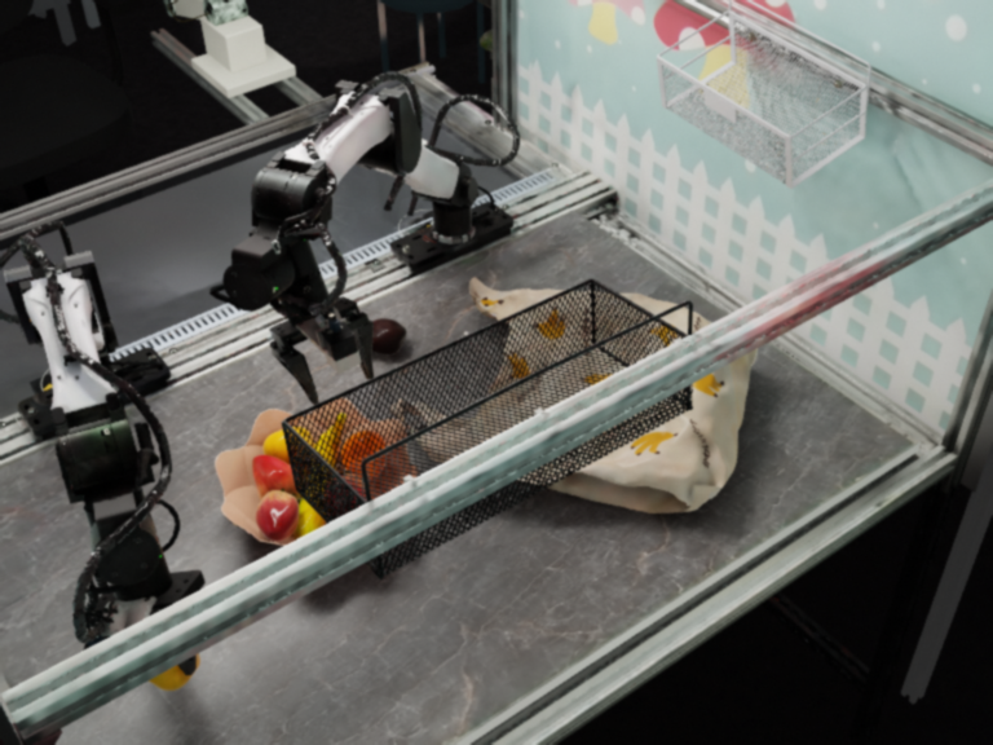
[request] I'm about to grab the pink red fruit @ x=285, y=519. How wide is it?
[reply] 5cm
